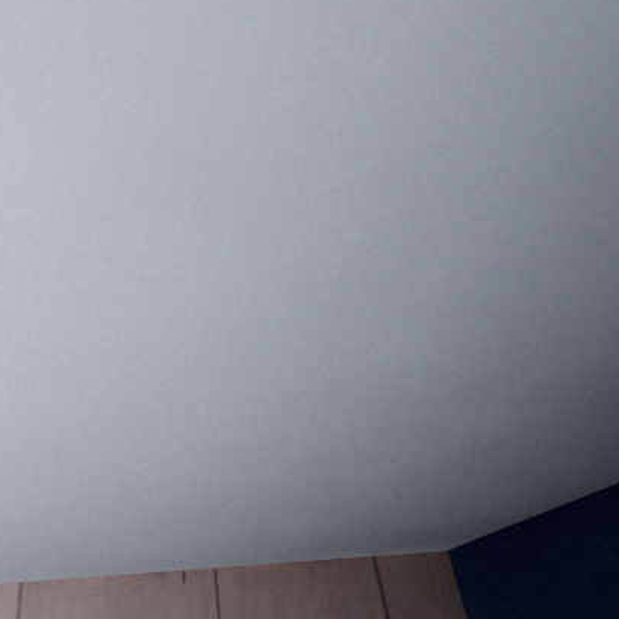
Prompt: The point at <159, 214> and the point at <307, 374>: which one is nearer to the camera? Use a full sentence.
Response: Of the point at <159, 214> and the point at <307, 374>, the camera is closer to the point at <159, 214>.

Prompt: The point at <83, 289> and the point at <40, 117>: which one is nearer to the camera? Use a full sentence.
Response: Of the point at <83, 289> and the point at <40, 117>, the camera is closer to the point at <40, 117>.

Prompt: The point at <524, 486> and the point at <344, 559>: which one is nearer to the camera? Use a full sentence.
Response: Of the point at <524, 486> and the point at <344, 559>, the camera is closer to the point at <524, 486>.

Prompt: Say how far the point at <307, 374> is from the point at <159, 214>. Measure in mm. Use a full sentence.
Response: A string stretched from the point at <307, 374> to the point at <159, 214> would measure 297 mm.

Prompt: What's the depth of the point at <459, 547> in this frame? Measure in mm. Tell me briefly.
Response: The point at <459, 547> sits 1764 mm from the camera.

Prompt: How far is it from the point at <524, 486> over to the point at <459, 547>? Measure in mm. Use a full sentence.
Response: The estimated distance from the point at <459, 547> to the point at <524, 486> is 616 mm.

